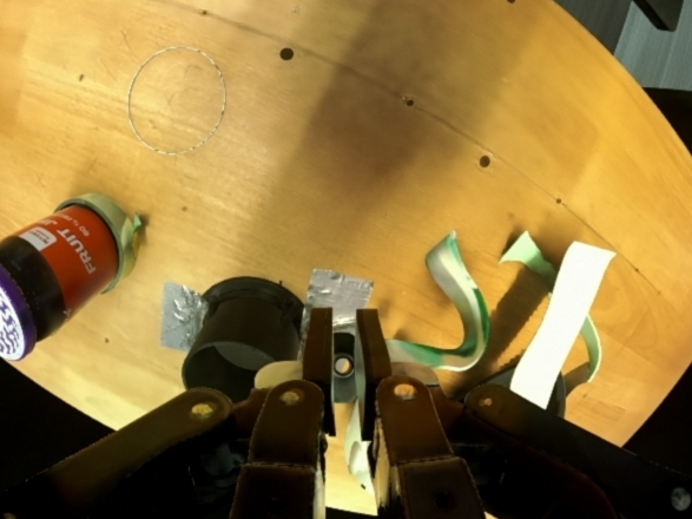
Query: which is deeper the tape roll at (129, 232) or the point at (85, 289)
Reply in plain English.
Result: Between the point at (85, 289) and the tape roll at (129, 232), the one that lies farther from the camera is the tape roll at (129, 232).
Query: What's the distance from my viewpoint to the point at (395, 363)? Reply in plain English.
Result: Seen from the camera, the point at (395, 363) lies at a depth of 90 millimetres.
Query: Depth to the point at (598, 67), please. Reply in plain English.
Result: From the viewpoint of this photo, the point at (598, 67) is 212 millimetres away.
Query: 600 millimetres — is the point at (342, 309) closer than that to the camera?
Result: Yes.
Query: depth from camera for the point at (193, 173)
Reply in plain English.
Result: The camera sees the point at (193, 173) at a depth of 235 millimetres.
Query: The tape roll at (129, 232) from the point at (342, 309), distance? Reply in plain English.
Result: From the tape roll at (129, 232) to the point at (342, 309) it is 179 millimetres.
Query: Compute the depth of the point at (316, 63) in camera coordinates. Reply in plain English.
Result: Looking through the camera, the point at (316, 63) is about 211 millimetres away.
